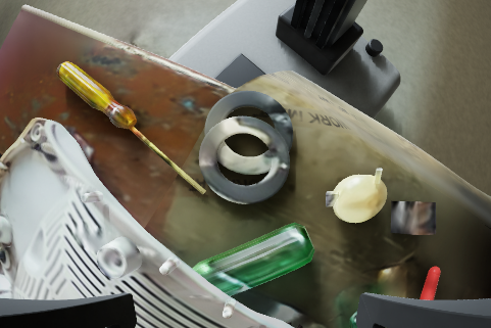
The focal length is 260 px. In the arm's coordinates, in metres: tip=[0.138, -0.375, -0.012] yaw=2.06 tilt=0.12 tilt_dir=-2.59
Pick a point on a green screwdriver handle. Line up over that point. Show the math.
Green screwdriver handle: pixel (238, 274)
Spot straight below the gripper: (247, 263)
Gap right in the image ~ -0.006 m
Gap up in the image ~ -0.008 m
Image right, in the arm's axes = (cos(yaw), sin(yaw)) = (cos(2.06), sin(2.06)) = (-0.470, 0.883)
Image up, in the arm's axes = (-sin(yaw), cos(yaw)) = (-0.883, -0.470)
Move = gap right * image right + gap up * image up = -0.006 * (-0.470, 0.883) + (-0.008) * (-0.883, -0.470) = (0.010, -0.002) m
New position = tip + move = (0.138, -0.375) + (0.010, -0.002) = (0.148, -0.377) m
Distance to move = sqrt(0.010**2 + (-0.002)**2) = 0.010 m
Lined up to begin with (within 0.02 m)? 0.010 < 0.02, so yes
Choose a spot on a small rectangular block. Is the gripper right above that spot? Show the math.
Small rectangular block: pixel (404, 223)
Spot straight below the gripper: (247, 263)
Gap right in the image ~ 0.118 m
Gap up in the image ~ 0.019 m
Image right, in the arm's axes = (cos(yaw), sin(yaw)) = (cos(2.06), sin(2.06)) = (-0.470, 0.883)
Image up, in the arm's axes = (-sin(yaw), cos(yaw)) = (-0.883, -0.470)
Move = gap right * image right + gap up * image up = 0.118 * (-0.470, 0.883) + 0.019 * (-0.883, -0.470) = (-0.072, 0.095) m
New position = tip + move = (0.138, -0.375) + (-0.072, 0.095) = (0.066, -0.280) m
Distance to move = sqrt((-0.072)**2 + 0.095**2) = 0.119 m
Lined up (within 0.02 m)? 0.119 >= 0.02, so no
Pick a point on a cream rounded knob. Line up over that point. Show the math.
Cream rounded knob: pixel (367, 197)
Spot straight below the gripper: (247, 263)
Gap right in the image ~ 0.078 m
Gap up in the image ~ 0.041 m
Image right, in the arm's axes = (cos(yaw), sin(yaw)) = (cos(2.06), sin(2.06)) = (-0.470, 0.883)
Image up, in the arm's axes = (-sin(yaw), cos(yaw)) = (-0.883, -0.470)
Move = gap right * image right + gap up * image up = 0.078 * (-0.470, 0.883) + 0.041 * (-0.883, -0.470) = (-0.073, 0.050) m
New position = tip + move = (0.138, -0.375) + (-0.073, 0.050) = (0.065, -0.325) m
Distance to move = sqrt((-0.073)**2 + 0.050**2) = 0.088 m
Lined up to begin with (within 0.02 m)? 0.088 >= 0.02, so no
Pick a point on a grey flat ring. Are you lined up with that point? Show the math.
Grey flat ring: pixel (276, 154)
Spot straight below the gripper: (247, 263)
Gap right in the image ~ 0.020 m
Gap up in the image ~ 0.072 m
Image right, in the arm's axes = (cos(yaw), sin(yaw)) = (cos(2.06), sin(2.06)) = (-0.470, 0.883)
Image up, in the arm's axes = (-sin(yaw), cos(yaw)) = (-0.883, -0.470)
Move = gap right * image right + gap up * image up = 0.020 * (-0.470, 0.883) + 0.072 * (-0.883, -0.470) = (-0.073, -0.016) m
New position = tip + move = (0.138, -0.375) + (-0.073, -0.016) = (0.065, -0.391) m
Distance to move = sqrt((-0.073)**2 + (-0.016)**2) = 0.075 m
Lined up (within 0.02 m)? 0.075 >= 0.02, so no
